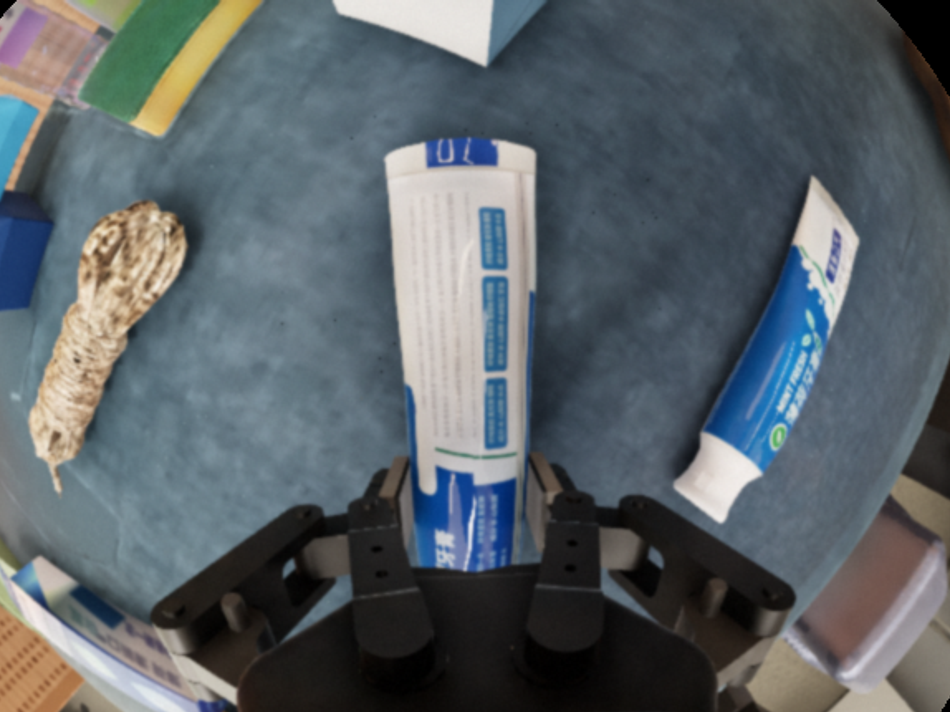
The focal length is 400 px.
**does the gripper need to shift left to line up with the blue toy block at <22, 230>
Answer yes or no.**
yes

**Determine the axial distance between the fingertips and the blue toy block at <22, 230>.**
7 millimetres along the approach axis.

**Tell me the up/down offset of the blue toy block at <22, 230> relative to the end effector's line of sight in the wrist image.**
135 millimetres up in the tool frame.

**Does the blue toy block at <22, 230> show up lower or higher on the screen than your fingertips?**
In the picture, the blue toy block at <22, 230> appears higher than the fingertips.

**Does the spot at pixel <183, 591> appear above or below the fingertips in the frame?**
The spot at pixel <183, 591> appears below the fingertips in the frame.

